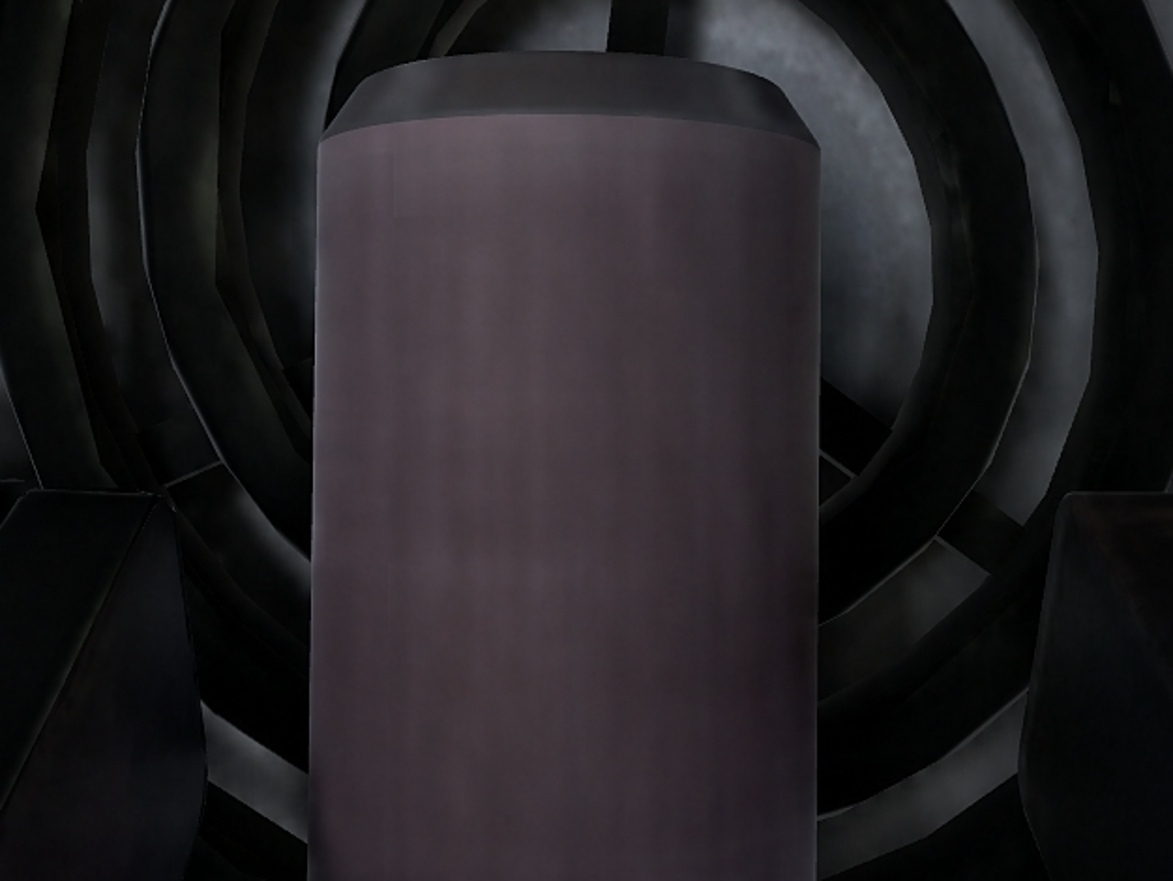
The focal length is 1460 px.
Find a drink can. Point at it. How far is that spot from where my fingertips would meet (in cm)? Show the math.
Where the fingertips would meet: pixel (611, 579), depth ≈ 8.4 cm
Drink can: pixel (475, 237), depth ≈ 6.8 cm
Forward = object depth − fingertip depth = 6.8 − 8.4 = -1.6 cm
Right of the fingertips ≈ -0.7 cm
Down from the fingertips ≈ -1.9 cm
Distance = √(forward² + right² + down²) = √((-1.6)² + (-0.7)² + (-1.9)²) = 2.6 cm
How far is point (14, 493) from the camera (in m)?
0.10
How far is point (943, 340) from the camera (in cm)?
9.8
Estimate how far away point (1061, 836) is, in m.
0.08
